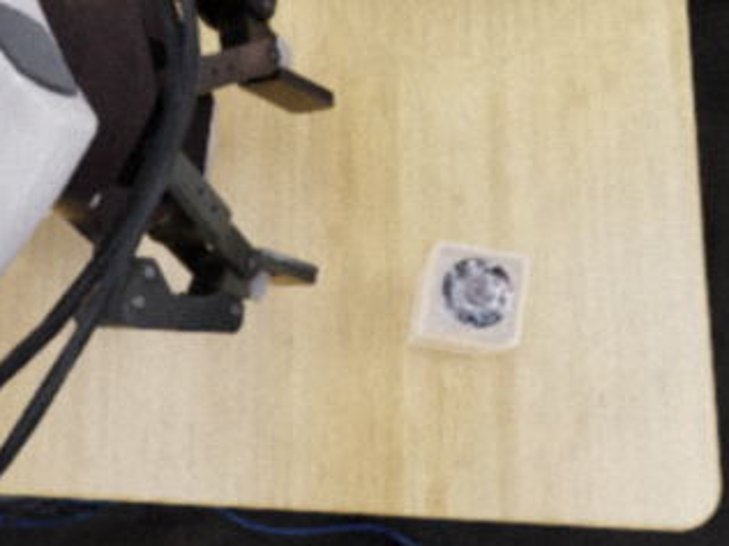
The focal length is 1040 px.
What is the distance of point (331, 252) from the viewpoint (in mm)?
516

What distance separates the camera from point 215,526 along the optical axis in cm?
125.2

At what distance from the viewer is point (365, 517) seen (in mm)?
1269

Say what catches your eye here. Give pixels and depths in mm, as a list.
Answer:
- small clear container [483, 321]: 434 mm

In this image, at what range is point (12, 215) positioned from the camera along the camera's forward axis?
8.66 inches

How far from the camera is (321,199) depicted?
520mm
